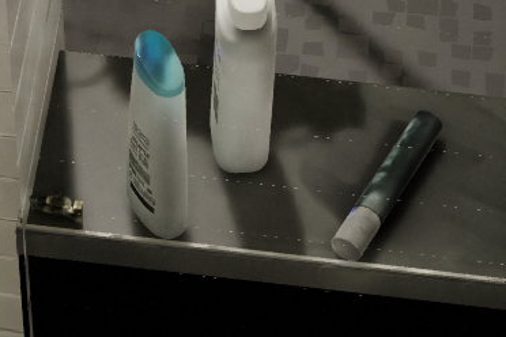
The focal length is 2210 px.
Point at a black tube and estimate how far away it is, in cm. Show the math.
Location: (395, 174)
Endpoints: (374, 176), (400, 194)
Size in the image = sqrt((400 - 374)^2 + (194 - 176)^2) = 32 px
True size: about 2.9 cm
Depth = focal length * true size / size in the image = 2210 * 2.9 / 32 = 200.3 cm
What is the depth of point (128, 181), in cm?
199.1
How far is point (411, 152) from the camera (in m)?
2.02
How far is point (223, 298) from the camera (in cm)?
203.8
